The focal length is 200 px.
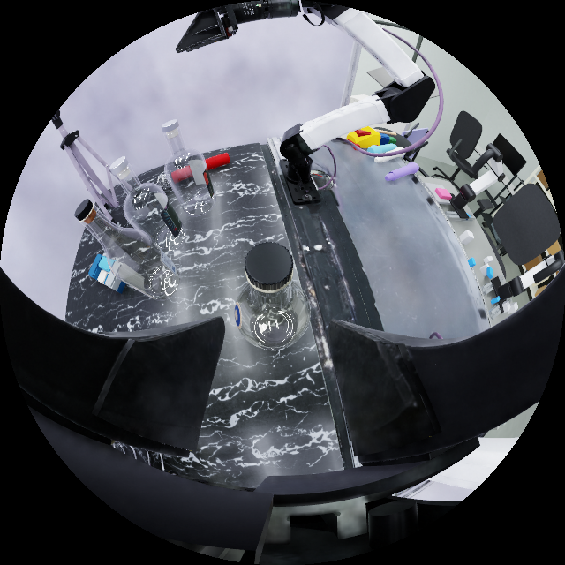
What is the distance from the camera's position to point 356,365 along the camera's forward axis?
0.069m

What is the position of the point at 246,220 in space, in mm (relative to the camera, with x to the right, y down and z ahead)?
(-83, -145, 434)

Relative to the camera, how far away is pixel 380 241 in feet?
1.404

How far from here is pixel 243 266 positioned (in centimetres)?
39.0

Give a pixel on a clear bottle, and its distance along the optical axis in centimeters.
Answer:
[267,320], 17.3 centimeters

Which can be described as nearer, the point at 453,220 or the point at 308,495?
the point at 308,495

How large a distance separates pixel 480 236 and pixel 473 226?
2.17 inches

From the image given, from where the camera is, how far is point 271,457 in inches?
10.02

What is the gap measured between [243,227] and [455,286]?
0.592 metres

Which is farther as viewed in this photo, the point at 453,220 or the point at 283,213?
the point at 453,220

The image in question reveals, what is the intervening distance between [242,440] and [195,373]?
317 mm

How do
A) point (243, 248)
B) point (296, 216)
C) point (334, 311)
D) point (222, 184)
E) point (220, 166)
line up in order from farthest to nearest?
point (220, 166)
point (222, 184)
point (296, 216)
point (243, 248)
point (334, 311)

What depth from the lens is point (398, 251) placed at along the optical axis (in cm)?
42.1

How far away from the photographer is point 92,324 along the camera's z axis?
1.054 ft

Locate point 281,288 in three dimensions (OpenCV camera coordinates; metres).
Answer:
(-0.001, 0.003, 0.117)

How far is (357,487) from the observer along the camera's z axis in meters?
0.021

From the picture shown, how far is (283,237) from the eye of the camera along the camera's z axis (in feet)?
1.375

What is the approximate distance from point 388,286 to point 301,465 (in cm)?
41.0
